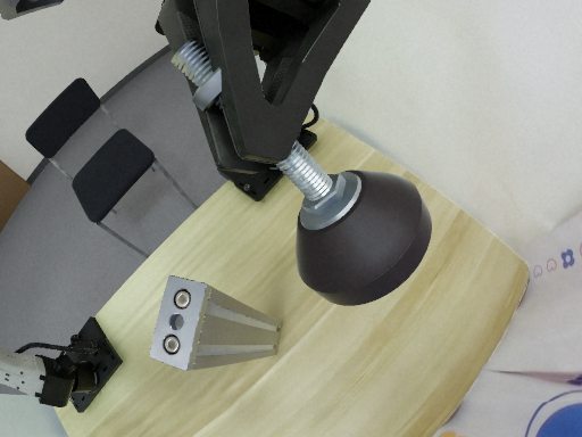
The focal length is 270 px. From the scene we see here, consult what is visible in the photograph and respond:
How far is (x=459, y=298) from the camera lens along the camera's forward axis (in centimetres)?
40.6

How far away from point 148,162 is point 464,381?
1.25 metres

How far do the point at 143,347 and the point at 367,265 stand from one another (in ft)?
1.73

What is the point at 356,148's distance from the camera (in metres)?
0.57

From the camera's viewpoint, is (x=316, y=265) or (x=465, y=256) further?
(x=465, y=256)

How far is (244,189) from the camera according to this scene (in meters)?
0.53

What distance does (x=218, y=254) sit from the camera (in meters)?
0.50

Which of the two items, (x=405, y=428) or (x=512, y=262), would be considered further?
(x=512, y=262)

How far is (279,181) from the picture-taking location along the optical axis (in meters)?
0.56

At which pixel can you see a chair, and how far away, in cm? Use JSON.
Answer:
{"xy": [55, 131], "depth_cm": 90.1}

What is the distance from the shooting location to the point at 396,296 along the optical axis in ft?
1.40

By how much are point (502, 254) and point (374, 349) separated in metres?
0.32

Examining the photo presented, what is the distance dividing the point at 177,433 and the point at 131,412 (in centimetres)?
11.1

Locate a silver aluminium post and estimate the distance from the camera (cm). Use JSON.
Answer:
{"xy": [193, 337], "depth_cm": 14.3}

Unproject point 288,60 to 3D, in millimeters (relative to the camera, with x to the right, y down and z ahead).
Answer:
(-1, -62, 95)

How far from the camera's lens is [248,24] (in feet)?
0.20

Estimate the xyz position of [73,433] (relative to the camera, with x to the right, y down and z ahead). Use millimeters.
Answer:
(-507, 499, 343)

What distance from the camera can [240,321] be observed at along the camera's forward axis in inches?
9.79

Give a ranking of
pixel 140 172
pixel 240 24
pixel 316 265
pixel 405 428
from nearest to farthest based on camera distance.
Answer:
pixel 240 24 → pixel 316 265 → pixel 405 428 → pixel 140 172
